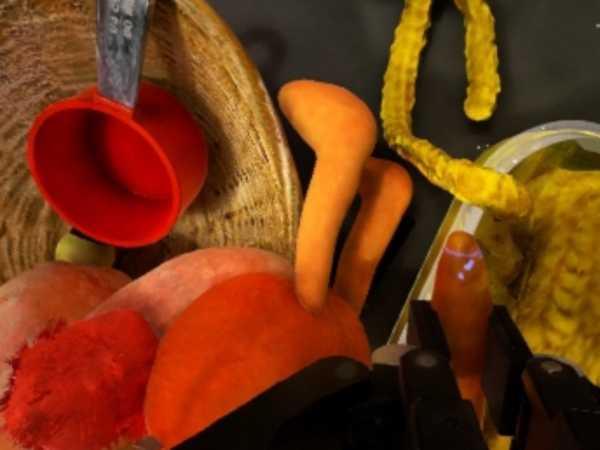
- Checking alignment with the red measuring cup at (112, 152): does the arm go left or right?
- left
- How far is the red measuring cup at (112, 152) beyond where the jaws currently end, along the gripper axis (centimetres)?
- 7.1cm
